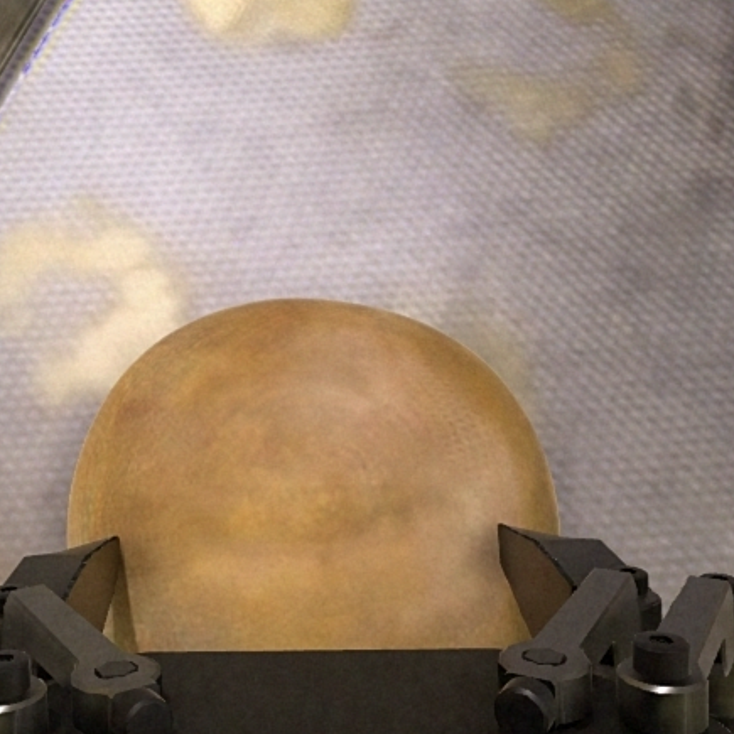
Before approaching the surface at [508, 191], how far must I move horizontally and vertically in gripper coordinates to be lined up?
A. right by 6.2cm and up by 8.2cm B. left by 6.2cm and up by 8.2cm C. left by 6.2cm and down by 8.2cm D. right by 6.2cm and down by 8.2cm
A.
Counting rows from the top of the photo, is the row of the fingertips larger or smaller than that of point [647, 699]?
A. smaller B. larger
A.
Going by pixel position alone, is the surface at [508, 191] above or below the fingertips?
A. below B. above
B.
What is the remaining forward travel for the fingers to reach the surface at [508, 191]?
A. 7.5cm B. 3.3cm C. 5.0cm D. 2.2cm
A.
